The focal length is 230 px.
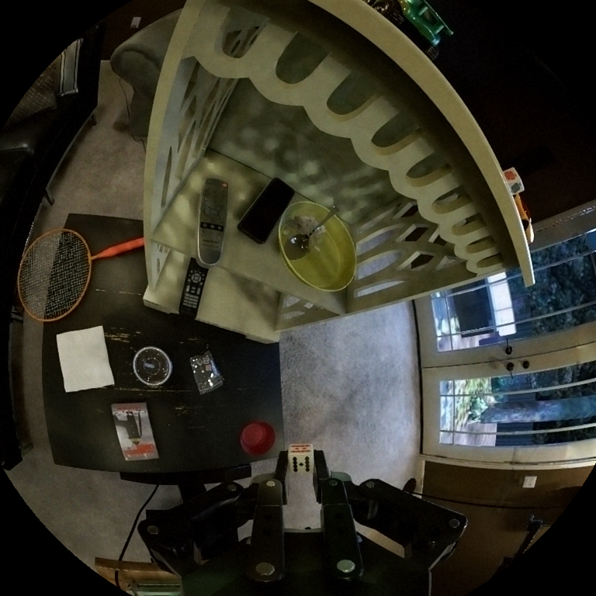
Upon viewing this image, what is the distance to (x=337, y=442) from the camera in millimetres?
1290

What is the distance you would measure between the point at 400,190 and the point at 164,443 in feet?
2.57

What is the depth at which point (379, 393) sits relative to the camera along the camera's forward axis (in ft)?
5.17

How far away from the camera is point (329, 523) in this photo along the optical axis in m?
0.06

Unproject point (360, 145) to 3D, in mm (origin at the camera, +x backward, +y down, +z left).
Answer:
(-134, -105, -43)

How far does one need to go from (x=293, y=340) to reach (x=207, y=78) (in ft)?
4.05

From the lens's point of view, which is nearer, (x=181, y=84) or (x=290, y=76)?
(x=181, y=84)

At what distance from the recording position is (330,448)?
4.106 ft

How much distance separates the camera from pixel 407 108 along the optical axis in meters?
0.10

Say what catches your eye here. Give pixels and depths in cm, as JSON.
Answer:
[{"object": "orange badminton racket", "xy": [121, 247], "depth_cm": 55.5}, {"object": "grey remote", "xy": [209, 236], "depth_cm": 31.4}, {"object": "paperback book", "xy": [129, 428], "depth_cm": 46.0}, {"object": "red bowl", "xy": [257, 438], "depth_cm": 67.5}, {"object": "white die", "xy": [304, 455], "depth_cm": 12.2}, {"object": "black phone", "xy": [266, 216], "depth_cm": 38.4}]

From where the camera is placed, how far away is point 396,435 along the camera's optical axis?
62.84 inches

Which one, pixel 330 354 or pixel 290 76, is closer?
pixel 290 76

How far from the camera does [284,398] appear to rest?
1.18 meters

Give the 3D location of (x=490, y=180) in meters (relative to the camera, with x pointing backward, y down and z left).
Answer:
(-0.103, -0.077, -0.126)

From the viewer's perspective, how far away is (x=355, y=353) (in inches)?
60.08

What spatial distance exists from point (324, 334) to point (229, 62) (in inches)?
55.21

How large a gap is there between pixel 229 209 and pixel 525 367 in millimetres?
2049

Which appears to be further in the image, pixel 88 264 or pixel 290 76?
pixel 88 264
